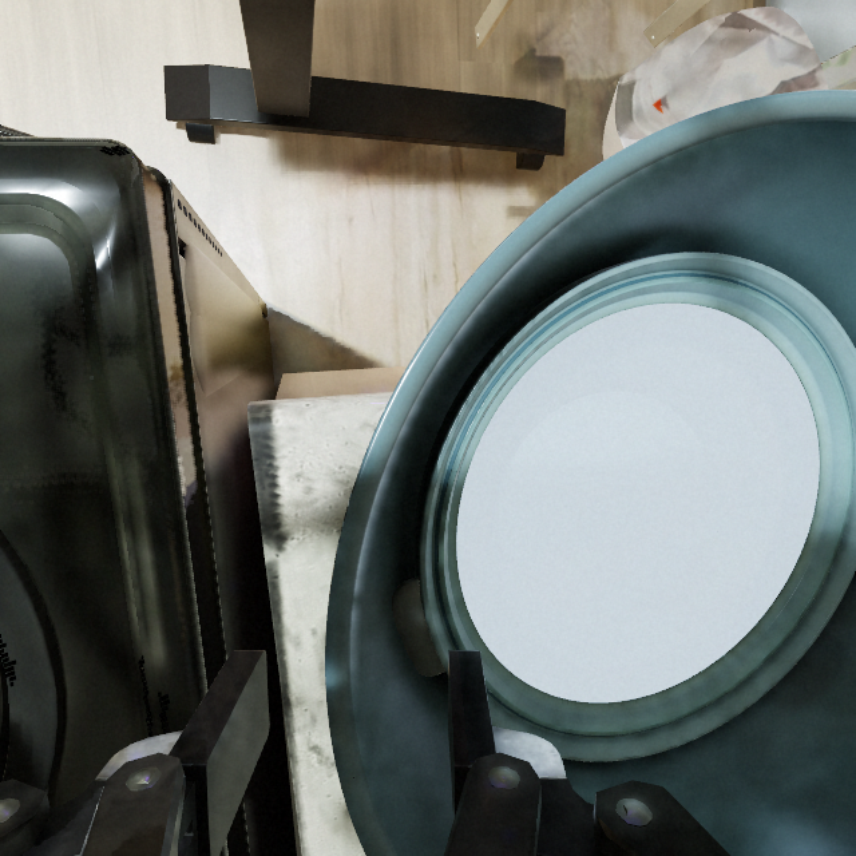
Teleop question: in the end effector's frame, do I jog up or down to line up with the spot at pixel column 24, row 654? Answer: In the gripper frame, pointing straight at the spot at pixel column 24, row 654 requires the gripper to move down.
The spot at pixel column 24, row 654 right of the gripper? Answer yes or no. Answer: No
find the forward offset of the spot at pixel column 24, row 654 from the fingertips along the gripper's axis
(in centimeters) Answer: Still 5.3 cm.
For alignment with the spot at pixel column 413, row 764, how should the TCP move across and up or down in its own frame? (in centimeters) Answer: Move 1.1 cm to the right and 6.2 cm down.
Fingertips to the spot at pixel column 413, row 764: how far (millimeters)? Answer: Around 82 mm to the spot at pixel column 413, row 764.
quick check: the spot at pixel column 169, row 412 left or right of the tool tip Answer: Pretty sure it's left.
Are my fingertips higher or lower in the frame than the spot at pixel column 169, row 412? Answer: In the frame, the fingertips appear lower than the spot at pixel column 169, row 412.
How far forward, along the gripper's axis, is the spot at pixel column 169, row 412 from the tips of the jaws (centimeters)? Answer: 6.4 cm or so.
